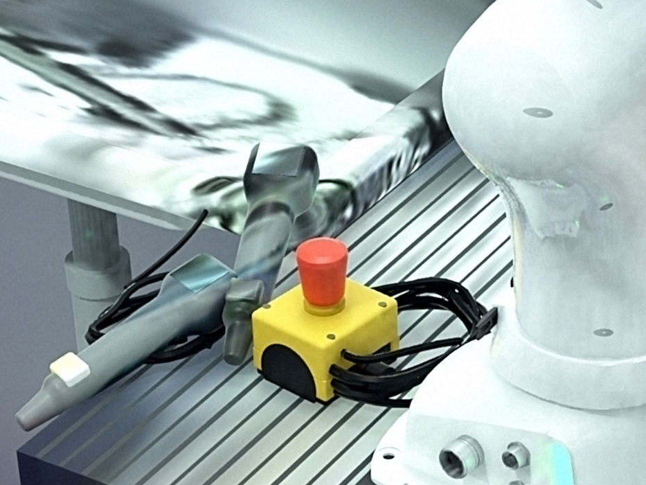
Input: Judging from the image, how far is the spot at pixel (x=568, y=138) from the spot at pixel (x=458, y=53), in m? Number only.
Output: 0.08
Input: Report the depth value at the spot at pixel (x=492, y=443). In m, please. Number only.
Output: 1.59
Input: Checking: how far is the spot at pixel (x=302, y=287) from my camera right now, in m? Number only.
Output: 1.75
Input: which is deeper the spot at pixel (x=458, y=103) or the spot at pixel (x=329, y=308)
Output: spot at pixel (x=329, y=308)
Input: Less than 2 meters from the camera: is that where the spot at pixel (x=458, y=53) is? True or false?
Output: true
Input: what depth is the spot at pixel (x=568, y=138) at
In m, please. Number only.
Output: 1.38
Input: What's the depth of the spot at pixel (x=640, y=213) in this frame, in m? Number only.
Output: 1.46
